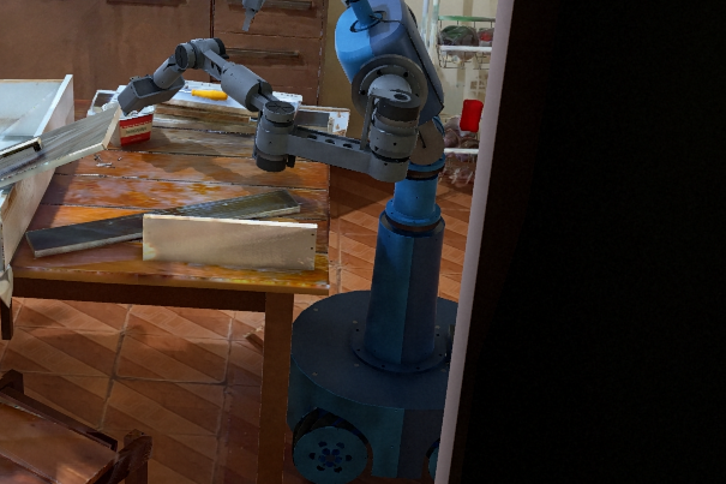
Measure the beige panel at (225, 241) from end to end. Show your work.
True size ~ 35.0 cm
Endpoints: (143, 236), (315, 247)
Size in pixels = sqrt((315 - 143)**2 + (247 - 236)**2) = 172 px
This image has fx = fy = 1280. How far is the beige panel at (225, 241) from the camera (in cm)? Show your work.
Depth = focal length * true size / size in pixels = 1280 * 35.0 / 172 = 260.5 cm
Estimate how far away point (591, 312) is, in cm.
150.0
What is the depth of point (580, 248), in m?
1.462
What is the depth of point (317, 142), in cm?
262.4
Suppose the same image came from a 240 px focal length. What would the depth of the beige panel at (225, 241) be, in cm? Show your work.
Depth = focal length * true size / size in pixels = 240 * 35.0 / 172 = 48.8 cm
